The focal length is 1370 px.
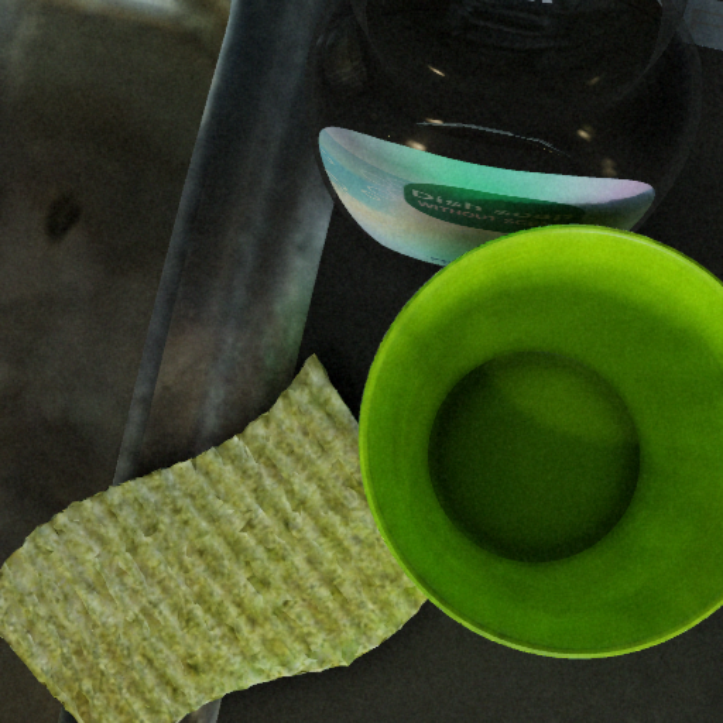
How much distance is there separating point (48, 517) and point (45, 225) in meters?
0.111

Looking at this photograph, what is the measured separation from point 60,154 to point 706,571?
0.331 metres

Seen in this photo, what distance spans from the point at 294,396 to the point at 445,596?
0.109m

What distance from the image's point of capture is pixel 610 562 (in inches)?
13.58

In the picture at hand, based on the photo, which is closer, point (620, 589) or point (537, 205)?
point (537, 205)

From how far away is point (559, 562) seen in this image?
371mm

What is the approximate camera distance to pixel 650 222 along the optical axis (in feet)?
1.277

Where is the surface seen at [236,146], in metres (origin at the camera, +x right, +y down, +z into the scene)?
(-0.036, -0.062, 0.393)

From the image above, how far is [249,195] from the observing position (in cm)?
39.1

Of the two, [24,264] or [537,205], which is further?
[24,264]

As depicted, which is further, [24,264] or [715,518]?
[24,264]

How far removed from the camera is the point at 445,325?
31.2cm

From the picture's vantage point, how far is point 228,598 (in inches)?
14.31

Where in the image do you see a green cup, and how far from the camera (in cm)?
[497, 418], 38.2 cm

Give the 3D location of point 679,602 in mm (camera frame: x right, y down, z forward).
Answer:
(65, 49, 280)

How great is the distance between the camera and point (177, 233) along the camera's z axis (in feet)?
1.286

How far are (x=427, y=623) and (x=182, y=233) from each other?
130 millimetres

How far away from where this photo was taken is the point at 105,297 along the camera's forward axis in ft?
1.705
